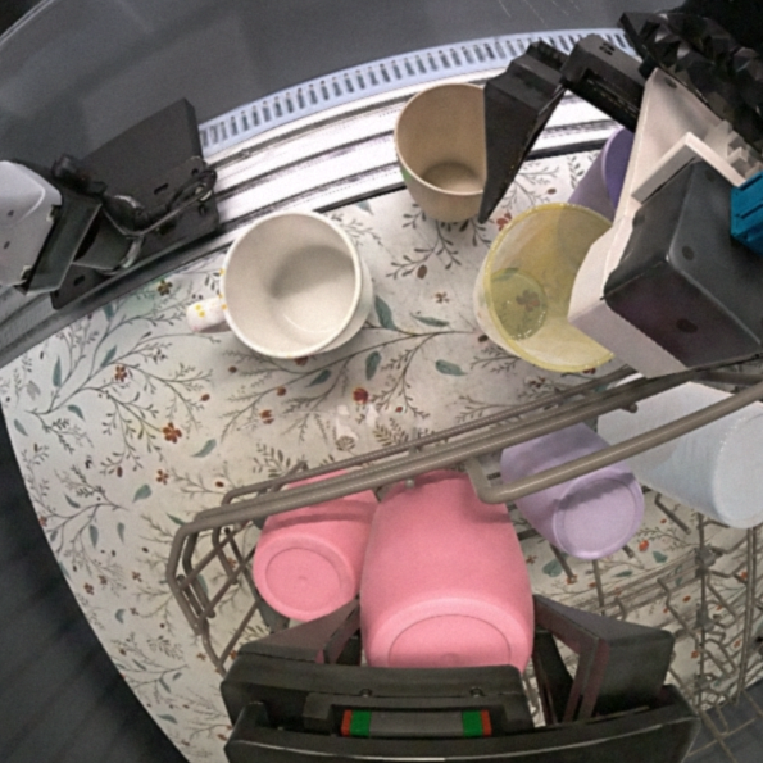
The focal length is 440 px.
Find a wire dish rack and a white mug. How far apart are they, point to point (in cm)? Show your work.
Wire dish rack: at (301, 498), depth ≈ 19.2 cm
White mug: at (276, 275), depth ≈ 32.0 cm
Difference across the image ≈ 14.9 cm
Depth difference = 32.0 − 19.2 = 12.8 cm
Straight-line distance = √(difference across the image² + depth difference²) = √(14.9² + 12.8²) = 19.6 cm
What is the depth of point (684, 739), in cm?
6.1
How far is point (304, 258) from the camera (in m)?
0.324
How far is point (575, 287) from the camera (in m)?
0.105
